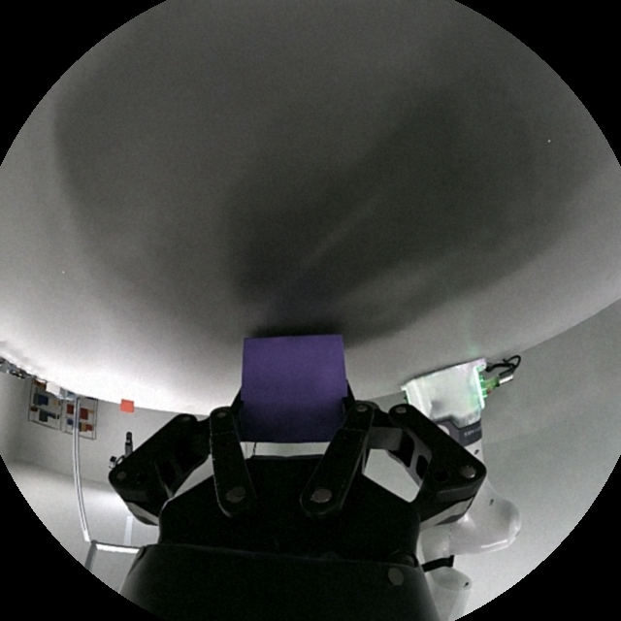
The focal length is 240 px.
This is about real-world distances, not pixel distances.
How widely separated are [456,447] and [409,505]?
0.029 metres

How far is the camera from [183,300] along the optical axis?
104 millimetres

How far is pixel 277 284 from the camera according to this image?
100mm

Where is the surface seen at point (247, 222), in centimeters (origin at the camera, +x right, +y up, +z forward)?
(-1.9, 2.7, 6.7)

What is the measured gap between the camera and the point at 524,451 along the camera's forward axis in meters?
0.320

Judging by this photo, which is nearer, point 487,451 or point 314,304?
point 314,304

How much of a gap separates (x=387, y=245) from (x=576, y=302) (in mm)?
312

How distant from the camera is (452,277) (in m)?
0.103

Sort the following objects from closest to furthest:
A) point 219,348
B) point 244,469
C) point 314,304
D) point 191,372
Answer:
point 244,469
point 314,304
point 219,348
point 191,372

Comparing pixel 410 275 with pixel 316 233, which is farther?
pixel 410 275

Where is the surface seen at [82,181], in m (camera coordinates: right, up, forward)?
(-0.067, 0.038, 0.038)

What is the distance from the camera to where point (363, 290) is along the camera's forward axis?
109mm

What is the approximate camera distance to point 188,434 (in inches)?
3.61

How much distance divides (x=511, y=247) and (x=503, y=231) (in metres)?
0.018

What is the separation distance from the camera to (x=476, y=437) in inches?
11.20

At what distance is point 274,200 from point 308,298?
5.8 cm

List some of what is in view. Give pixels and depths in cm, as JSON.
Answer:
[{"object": "purple block", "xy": [302, 385], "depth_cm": 12.6}]

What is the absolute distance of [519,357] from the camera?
1.108 feet
